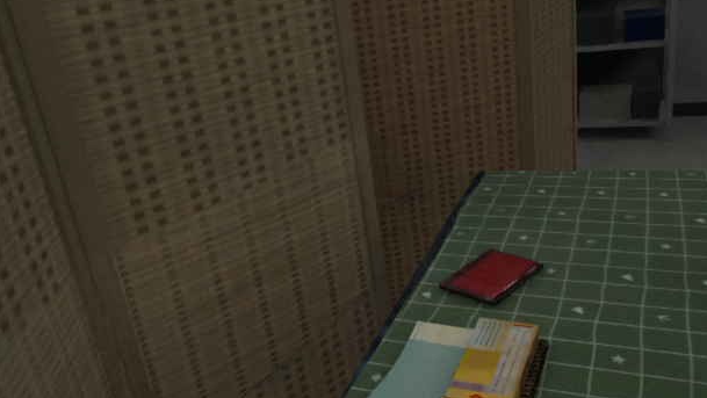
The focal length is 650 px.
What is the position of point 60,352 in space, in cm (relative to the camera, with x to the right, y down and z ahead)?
(-27.5, 14.4, 60.7)

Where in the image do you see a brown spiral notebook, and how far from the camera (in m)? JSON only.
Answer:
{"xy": [531, 377], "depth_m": 0.687}

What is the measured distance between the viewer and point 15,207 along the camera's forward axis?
22.18 inches

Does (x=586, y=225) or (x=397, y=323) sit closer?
(x=397, y=323)

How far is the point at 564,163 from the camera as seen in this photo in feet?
5.928

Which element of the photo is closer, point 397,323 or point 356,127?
point 397,323

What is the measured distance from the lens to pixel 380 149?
1.442 metres

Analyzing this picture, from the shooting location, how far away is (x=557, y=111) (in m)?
1.691

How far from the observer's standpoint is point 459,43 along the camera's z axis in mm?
1383

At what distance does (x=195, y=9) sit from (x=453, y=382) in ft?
1.604

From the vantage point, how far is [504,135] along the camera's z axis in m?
1.467

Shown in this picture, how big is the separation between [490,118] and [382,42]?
300 mm

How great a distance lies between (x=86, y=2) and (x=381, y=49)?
80.5 centimetres

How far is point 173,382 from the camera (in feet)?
2.582

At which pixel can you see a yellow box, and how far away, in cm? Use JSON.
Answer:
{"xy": [500, 360], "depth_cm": 68.3}

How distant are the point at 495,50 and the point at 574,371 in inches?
34.02

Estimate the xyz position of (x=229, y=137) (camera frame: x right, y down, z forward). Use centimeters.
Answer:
(-15.0, -7.4, 78.0)

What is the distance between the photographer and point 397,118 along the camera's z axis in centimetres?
142.3
